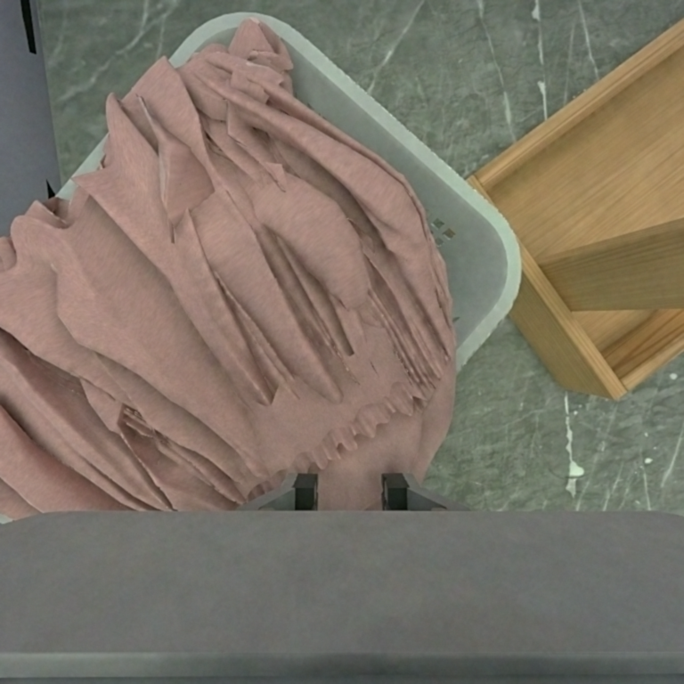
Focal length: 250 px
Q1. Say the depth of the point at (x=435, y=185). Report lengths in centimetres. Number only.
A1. 16.4

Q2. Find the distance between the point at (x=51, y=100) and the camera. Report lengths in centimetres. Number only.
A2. 25.7

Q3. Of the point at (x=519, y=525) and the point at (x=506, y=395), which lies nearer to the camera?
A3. point at (x=519, y=525)

